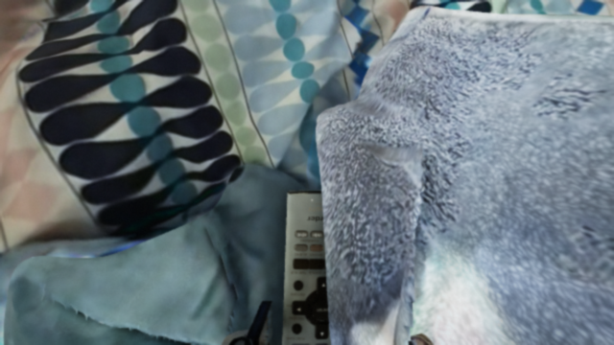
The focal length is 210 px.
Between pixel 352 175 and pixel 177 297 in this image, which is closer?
pixel 352 175

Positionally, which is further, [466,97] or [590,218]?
[466,97]

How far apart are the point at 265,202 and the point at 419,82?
0.129 m

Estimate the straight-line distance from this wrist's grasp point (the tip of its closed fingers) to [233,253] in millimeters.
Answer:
74

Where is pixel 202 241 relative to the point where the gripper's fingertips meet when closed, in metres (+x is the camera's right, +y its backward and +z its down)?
(-0.086, -0.008, -0.045)

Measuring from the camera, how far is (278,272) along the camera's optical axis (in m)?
0.155

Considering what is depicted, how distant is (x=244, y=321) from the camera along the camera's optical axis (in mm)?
145

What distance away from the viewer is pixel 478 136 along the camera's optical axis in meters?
0.104

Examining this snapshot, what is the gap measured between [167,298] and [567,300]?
198 millimetres

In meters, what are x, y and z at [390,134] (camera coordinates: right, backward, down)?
(0.048, -0.118, -0.022)

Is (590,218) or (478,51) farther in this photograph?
(478,51)

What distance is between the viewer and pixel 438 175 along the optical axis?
0.363ft

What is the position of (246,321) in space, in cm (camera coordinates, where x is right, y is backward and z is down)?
(-4.3, -14.6, 10.5)

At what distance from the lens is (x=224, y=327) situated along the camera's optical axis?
0.466 ft

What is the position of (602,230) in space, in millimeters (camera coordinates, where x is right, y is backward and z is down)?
(98, -68, 19)

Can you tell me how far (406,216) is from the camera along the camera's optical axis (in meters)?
0.095

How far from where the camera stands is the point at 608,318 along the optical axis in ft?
0.217

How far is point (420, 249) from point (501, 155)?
5.8 cm

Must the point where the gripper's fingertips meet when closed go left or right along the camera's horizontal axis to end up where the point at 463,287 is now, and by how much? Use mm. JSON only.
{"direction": "right", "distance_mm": 66}

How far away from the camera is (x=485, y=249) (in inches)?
3.71

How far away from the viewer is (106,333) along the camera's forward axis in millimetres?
120

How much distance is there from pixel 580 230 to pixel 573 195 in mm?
12

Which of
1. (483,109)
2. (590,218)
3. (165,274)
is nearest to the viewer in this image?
(590,218)

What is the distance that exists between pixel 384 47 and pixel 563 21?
88mm

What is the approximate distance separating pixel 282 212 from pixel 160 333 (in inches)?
4.12

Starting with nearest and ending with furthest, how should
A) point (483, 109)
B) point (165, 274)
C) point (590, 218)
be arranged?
point (590, 218) < point (483, 109) < point (165, 274)
